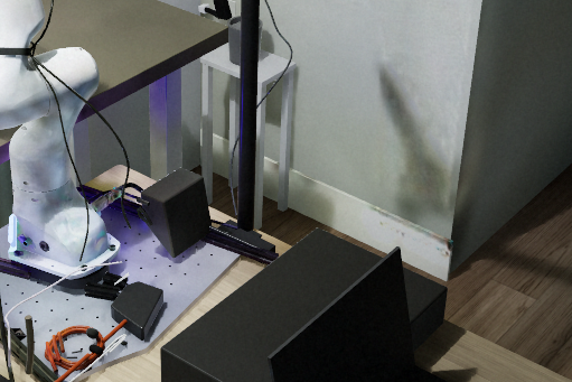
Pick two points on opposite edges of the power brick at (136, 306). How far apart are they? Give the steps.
True size: about 8.1 cm
Opposite edges: (117, 296), (155, 317)
Apparent size = sqrt((155 - 117)^2 + (317 - 296)^2) = 43 px
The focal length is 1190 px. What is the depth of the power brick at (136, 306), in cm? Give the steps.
Distance = focal length * true size / apparent size = 1190 * 8.1 / 43 = 224.2 cm
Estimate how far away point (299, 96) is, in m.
3.653
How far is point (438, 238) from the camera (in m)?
3.506
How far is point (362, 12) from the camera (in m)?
3.376
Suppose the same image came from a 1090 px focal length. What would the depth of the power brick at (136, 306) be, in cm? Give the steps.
Distance = focal length * true size / apparent size = 1090 * 8.1 / 43 = 205.3 cm
